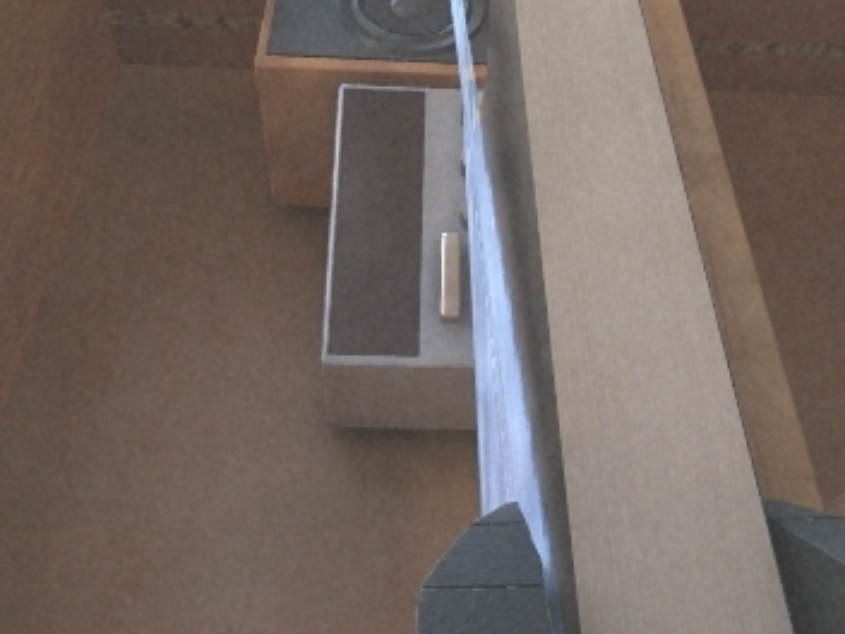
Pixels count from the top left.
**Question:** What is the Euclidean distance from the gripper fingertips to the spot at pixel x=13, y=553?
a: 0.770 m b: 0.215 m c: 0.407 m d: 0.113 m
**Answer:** c: 0.407 m

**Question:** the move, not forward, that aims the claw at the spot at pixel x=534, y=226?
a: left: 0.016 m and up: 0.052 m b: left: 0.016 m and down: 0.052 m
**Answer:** a: left: 0.016 m and up: 0.052 m

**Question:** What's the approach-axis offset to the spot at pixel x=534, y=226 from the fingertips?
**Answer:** 0.007 m

